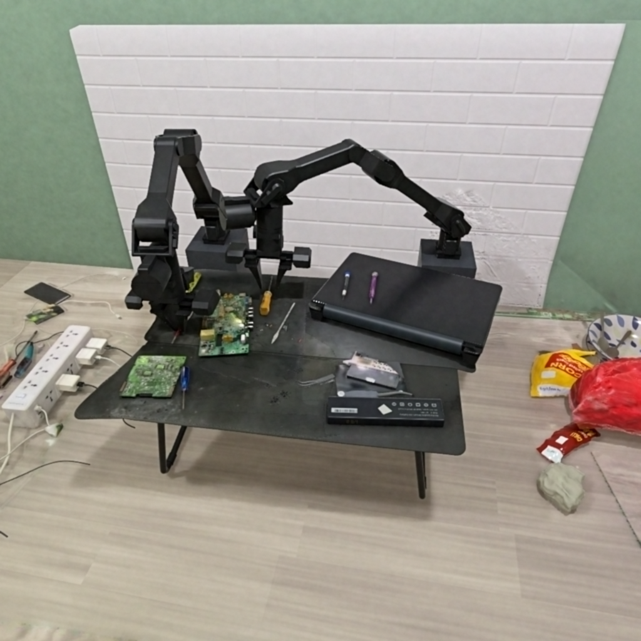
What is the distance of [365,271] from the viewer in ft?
3.964

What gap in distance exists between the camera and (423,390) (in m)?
0.969

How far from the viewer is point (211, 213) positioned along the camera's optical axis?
132.6 cm

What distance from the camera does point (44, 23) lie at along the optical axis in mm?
1395

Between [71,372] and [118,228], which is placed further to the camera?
[118,228]

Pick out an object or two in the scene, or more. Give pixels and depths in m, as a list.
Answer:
- small green circuit board (139,381): 0.985 m
- white power strip (59,358): 1.389 m

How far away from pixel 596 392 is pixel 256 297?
78.9 centimetres

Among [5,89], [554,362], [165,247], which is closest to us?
[165,247]

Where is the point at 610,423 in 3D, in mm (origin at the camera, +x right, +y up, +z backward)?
(645, -229, -1129)

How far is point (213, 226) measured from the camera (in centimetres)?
137.3

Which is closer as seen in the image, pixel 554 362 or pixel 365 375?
pixel 365 375

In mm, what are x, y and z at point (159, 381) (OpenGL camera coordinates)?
(-312, -119, -984)

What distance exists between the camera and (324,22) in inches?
49.70

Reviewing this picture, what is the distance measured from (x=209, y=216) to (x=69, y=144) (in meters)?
0.618

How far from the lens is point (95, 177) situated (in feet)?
5.471

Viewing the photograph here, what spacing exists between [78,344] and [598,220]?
150.8 centimetres

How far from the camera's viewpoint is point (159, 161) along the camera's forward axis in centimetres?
98.5

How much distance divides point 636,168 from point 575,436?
2.375ft
